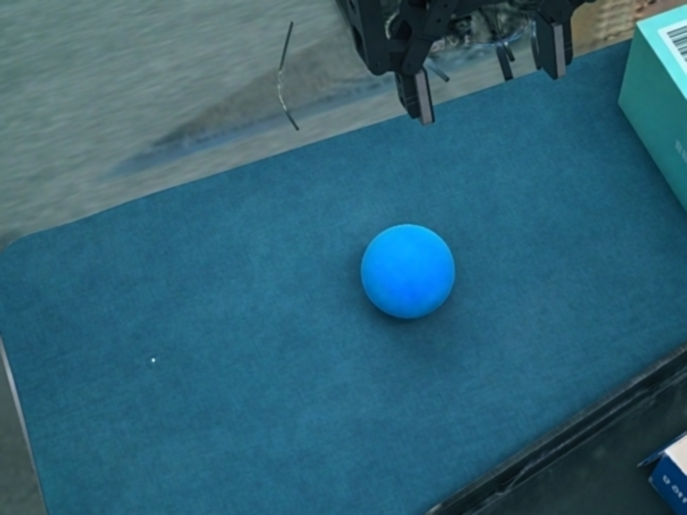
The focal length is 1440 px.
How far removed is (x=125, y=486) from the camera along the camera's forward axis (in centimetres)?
93.6

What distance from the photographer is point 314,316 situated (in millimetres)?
998

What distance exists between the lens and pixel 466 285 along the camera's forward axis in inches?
39.71

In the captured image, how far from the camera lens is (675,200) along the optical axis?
104.1 cm

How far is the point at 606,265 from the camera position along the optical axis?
101.5cm

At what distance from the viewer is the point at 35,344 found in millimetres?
992

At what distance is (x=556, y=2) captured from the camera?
78.8 cm

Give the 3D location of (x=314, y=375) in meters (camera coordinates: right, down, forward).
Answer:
(-0.020, 0.080, 0.975)

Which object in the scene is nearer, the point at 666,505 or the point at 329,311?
the point at 666,505

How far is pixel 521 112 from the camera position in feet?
3.563

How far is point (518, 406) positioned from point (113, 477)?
10.66 inches

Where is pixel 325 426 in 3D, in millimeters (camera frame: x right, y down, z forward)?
(-12, 112, 955)

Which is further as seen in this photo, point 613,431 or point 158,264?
point 158,264

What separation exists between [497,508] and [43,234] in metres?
0.380

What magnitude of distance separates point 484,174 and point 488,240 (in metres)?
0.057

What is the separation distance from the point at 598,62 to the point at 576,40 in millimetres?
109

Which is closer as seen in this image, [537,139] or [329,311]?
[329,311]
